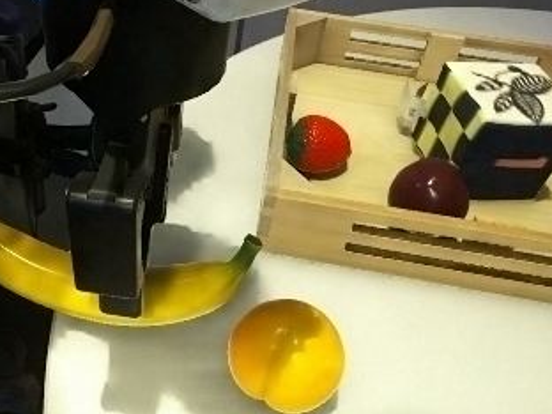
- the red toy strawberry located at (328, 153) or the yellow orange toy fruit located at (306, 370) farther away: The red toy strawberry.
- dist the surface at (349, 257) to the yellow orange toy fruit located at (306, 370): 0.13 m.
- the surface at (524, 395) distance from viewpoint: 0.37 m.
